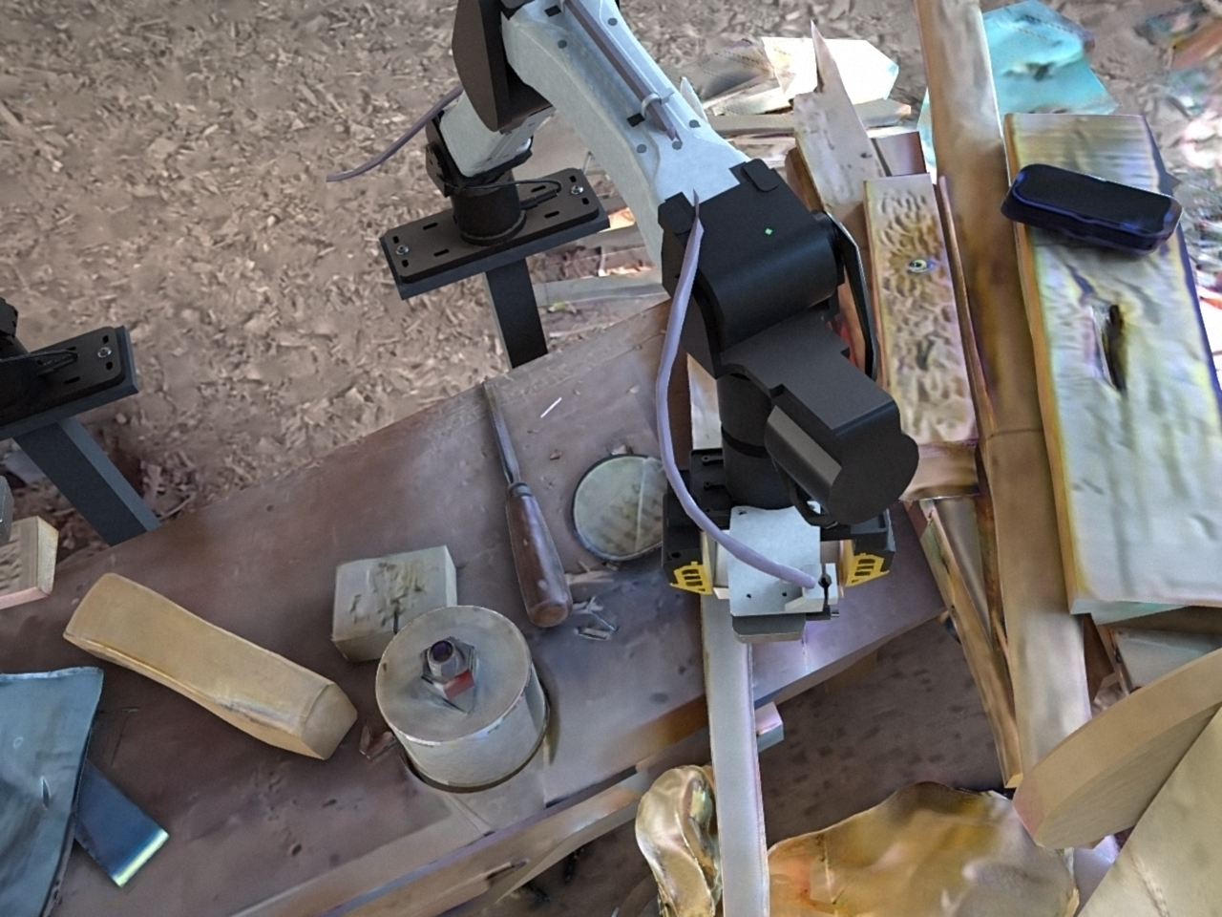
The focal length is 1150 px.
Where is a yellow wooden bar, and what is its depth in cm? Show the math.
Position in the image: (264, 705)
Endpoints: (81, 601), (344, 734)
Span in pixels = √((344 - 81)² + (734 - 601)²) = 295 px
Actual span ≈ 22.2 cm
Depth = focal length · actual span / span in pixels = 1150 · 22.2 / 295 = 86.5 cm
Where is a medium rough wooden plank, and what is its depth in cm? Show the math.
Position in the image: (915, 286)
Endpoints: (879, 341), (960, 332)
Span in pixels = √((960 - 879)² + (341 - 332)²) = 81 px
Actual span ≈ 6.0 cm
Depth = focal length · actual span / span in pixels = 1150 · 6.0 / 81 = 85.2 cm
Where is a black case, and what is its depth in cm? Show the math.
Position in the image: (1136, 212)
Endpoints: (1010, 187), (1175, 231)
Span in pixels = √((1175 - 1010)² + (231 - 187)²) = 171 px
Actual span ≈ 12.0 cm
Depth = focal length · actual span / span in pixels = 1150 · 12.0 / 171 = 80.7 cm
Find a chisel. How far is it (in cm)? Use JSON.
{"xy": [547, 571], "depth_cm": 84.6}
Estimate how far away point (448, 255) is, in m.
1.075
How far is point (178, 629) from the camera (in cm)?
82.3
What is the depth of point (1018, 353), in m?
0.857
